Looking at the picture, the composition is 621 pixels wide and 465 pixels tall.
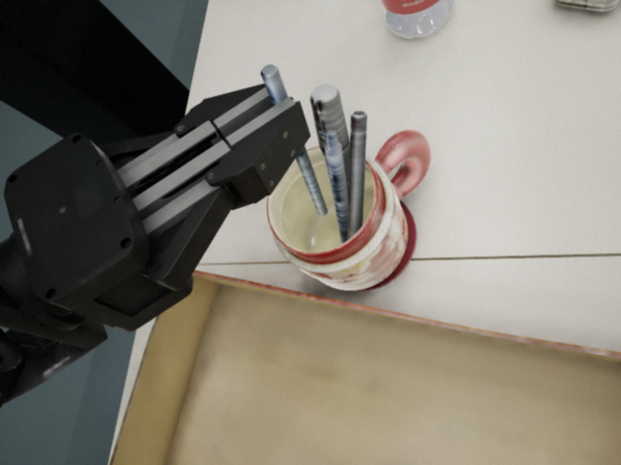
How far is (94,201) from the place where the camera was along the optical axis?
0.18 meters

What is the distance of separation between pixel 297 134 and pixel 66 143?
0.358 ft

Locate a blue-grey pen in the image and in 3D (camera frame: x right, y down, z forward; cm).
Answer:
(344, 209), at (2.3, -1.6, 28.9)

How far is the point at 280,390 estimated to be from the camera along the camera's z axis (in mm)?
338

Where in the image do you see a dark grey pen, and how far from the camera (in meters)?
[356, 181], 0.270 meters

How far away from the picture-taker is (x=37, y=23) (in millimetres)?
535

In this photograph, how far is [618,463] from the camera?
24.7 centimetres

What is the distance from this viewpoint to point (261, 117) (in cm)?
19.8

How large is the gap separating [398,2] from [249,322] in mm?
306

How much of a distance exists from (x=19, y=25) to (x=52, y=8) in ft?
0.20

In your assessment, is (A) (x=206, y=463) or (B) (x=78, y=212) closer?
(B) (x=78, y=212)

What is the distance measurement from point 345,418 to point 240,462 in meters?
0.09

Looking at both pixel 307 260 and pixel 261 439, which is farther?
pixel 261 439

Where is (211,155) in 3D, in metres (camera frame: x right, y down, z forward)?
(-0.046, -0.036, 0.194)

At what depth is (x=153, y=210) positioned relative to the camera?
0.636 ft

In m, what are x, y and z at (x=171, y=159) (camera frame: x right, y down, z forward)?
(-0.065, -0.034, 0.199)

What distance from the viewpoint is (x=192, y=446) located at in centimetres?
35.1

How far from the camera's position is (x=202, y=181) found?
19.5 centimetres

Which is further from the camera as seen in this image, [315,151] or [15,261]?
[315,151]
